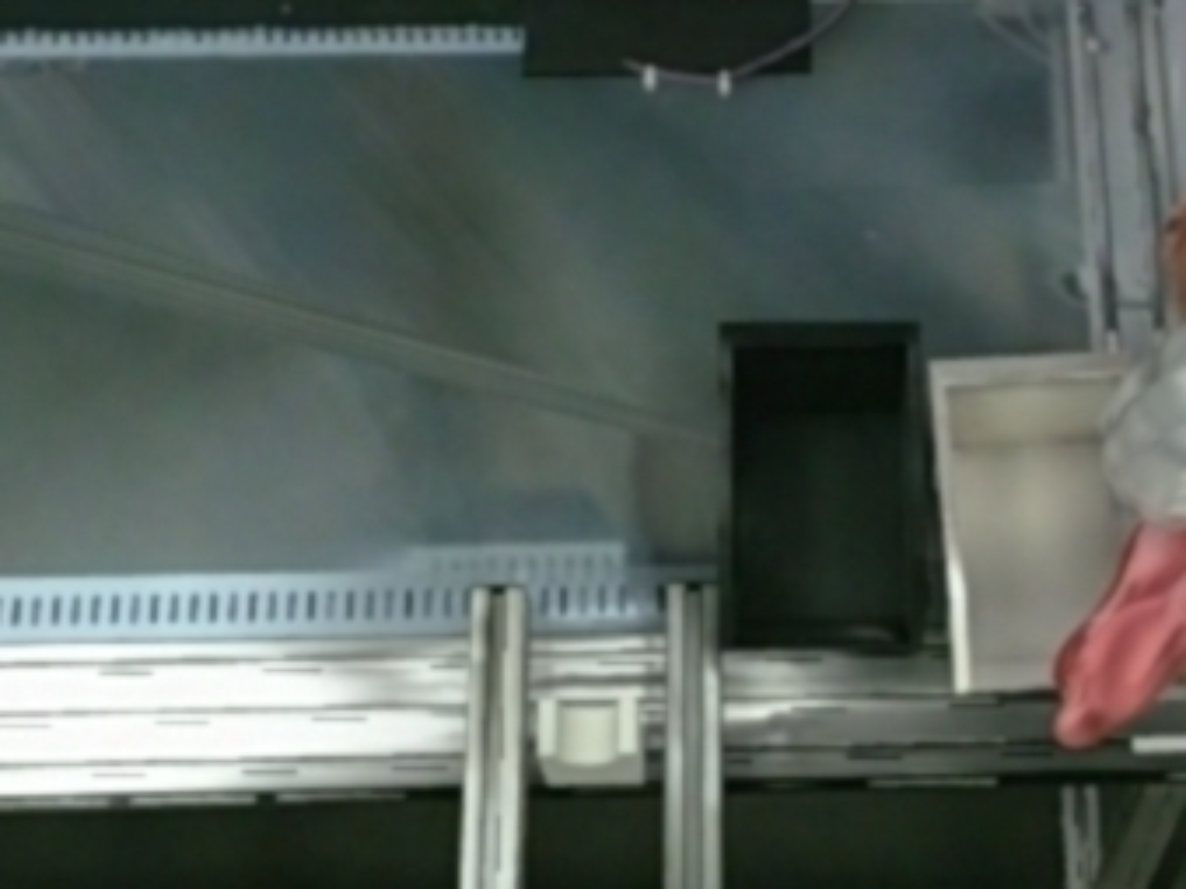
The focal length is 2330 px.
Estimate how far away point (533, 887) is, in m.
2.051
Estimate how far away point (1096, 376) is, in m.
1.299
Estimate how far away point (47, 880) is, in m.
2.036
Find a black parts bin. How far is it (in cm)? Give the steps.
Location: (827, 393)
Edge pixels: (822, 322), (822, 650)
Apparent size = 650 - 322 = 328 px
True size ≈ 18.5 cm
Depth = focal length × true size / apparent size = 2330 × 18.5 / 328 = 131.4 cm
